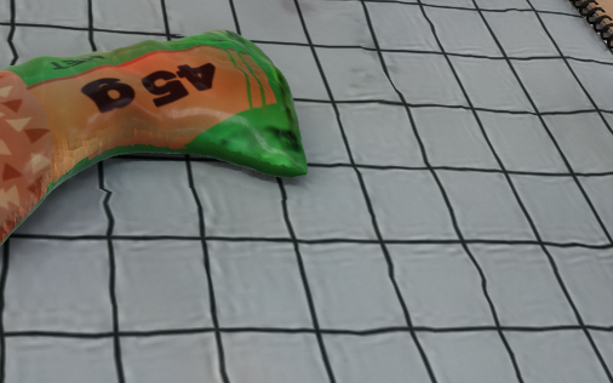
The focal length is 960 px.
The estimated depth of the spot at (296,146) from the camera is 41.5 centimetres.
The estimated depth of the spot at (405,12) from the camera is 54.4 centimetres.
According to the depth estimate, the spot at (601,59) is 55.2 centimetres from the camera.
